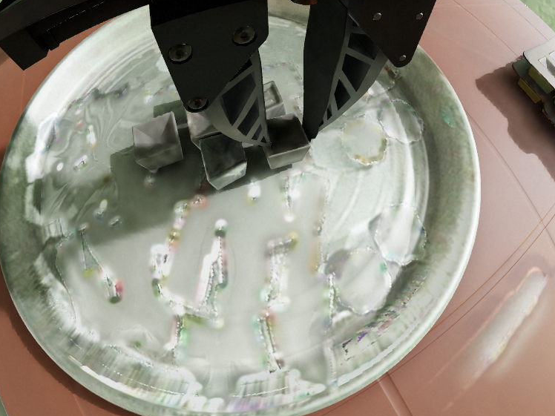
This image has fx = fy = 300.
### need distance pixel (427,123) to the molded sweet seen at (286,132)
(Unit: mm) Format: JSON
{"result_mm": 92}

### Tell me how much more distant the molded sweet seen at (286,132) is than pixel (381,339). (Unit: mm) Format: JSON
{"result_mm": 33}

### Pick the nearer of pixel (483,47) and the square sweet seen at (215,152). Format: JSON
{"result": "square sweet seen at (215,152)"}

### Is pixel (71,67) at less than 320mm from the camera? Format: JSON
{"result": true}

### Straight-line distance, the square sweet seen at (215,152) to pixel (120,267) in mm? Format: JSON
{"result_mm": 76}

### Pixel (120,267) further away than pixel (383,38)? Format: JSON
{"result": true}

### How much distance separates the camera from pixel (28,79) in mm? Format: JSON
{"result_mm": 193}

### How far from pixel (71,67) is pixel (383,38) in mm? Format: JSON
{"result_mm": 217}

